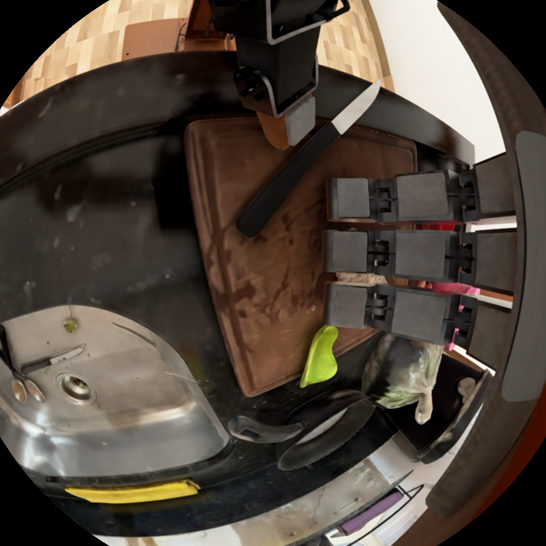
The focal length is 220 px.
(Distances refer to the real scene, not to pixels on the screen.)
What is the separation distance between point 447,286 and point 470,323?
11.74 inches

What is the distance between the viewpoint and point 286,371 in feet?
0.675

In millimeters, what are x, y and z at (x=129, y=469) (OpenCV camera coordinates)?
(-266, 366, 226)

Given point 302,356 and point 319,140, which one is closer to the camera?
point 319,140

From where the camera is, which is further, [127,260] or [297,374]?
[297,374]

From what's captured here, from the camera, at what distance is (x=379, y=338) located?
1.013 ft

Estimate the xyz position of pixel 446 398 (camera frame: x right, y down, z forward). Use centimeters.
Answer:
(30.9, 22.3, 25.9)

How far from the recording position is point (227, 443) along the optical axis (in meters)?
0.272

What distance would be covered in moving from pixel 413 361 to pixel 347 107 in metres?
0.302

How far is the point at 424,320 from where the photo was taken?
0.106 meters

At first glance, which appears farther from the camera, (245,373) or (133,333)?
(133,333)

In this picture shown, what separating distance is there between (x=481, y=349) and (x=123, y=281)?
21.9 cm

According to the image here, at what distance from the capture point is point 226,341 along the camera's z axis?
163 millimetres

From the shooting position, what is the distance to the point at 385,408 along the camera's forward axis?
385mm

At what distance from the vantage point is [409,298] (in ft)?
0.373

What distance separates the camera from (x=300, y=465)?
297mm

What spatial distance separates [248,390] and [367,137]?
0.259 m
